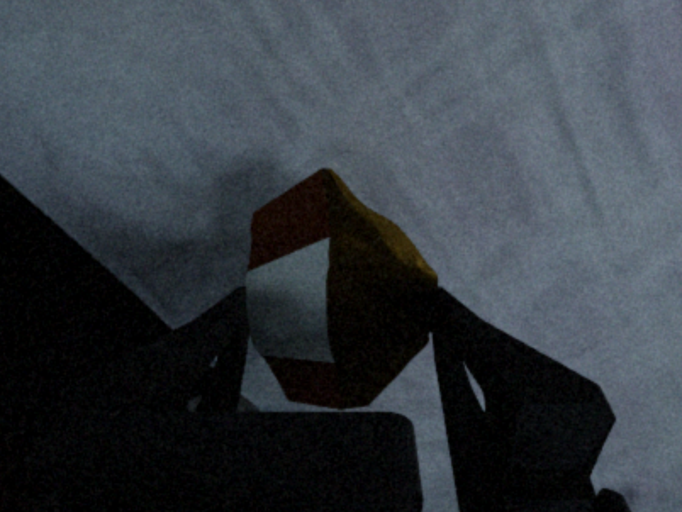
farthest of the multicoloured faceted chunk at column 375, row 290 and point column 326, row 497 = The multicoloured faceted chunk at column 375, row 290
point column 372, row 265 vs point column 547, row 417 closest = Point column 547, row 417
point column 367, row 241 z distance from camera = 15.4 centimetres
